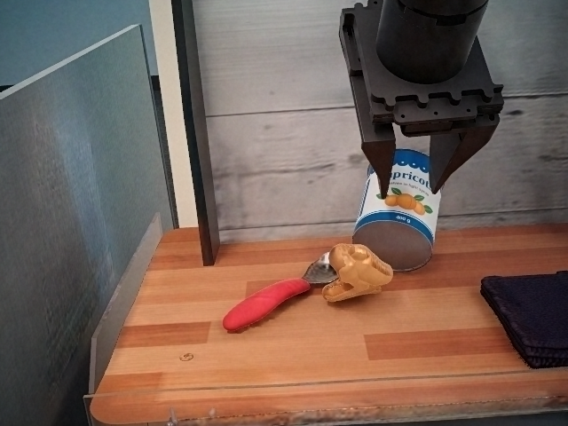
> Distance from the point at 195,324 to the point at 165,185 (centimeters)? Use a full sentence.
distance from the point at 165,185 to the point at 195,324 is roughly 60.6 cm
> Guess how far the point at 190,266 is from the lens. Answer in centimeters. Use a full sentence.
Measured from the camera, the point at 190,266 is 55.8 cm away.
> Which is the more faraway one, the point at 165,185 or the point at 563,302? Use a full sentence.
Of the point at 165,185 and the point at 563,302, the one sitting further away is the point at 165,185.
> i need the depth for the golden brown chicken wing at 352,275
Answer in centimeters. Use a full sentence.
The camera sees the golden brown chicken wing at 352,275 at a depth of 43.8 cm.
> What's the distance to the red handled utensil at 275,293 from the camera position (centimeters)? Use a full sentence.
The distance from the camera to the red handled utensil at 275,293 comes out to 47.2 cm.
> Compare the point at 140,76 with the point at 314,360: which one is closer to the camera? Use a full sentence.
In the depth comparison of the point at 140,76 and the point at 314,360, the closer one is the point at 314,360.
> Are the camera and the point at 195,324 more than 81 cm apart?
nope
